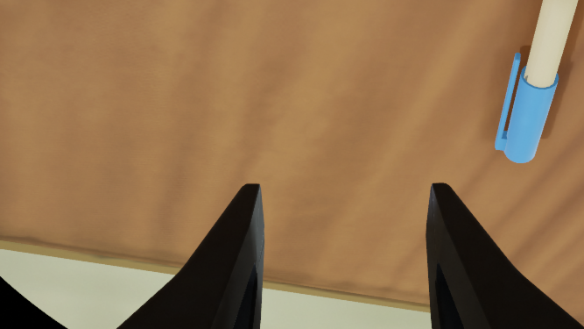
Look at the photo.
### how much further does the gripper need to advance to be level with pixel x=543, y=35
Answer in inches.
Roughly 3 in.

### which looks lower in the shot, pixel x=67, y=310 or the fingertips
Pixel x=67, y=310 is lower in the shot.

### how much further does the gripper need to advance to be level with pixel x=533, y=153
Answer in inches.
Roughly 3 in.

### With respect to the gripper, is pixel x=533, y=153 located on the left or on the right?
Right, judging by the image.

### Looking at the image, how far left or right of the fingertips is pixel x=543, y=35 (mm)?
Approximately 56 mm to the right.

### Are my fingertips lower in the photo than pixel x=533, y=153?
Yes.

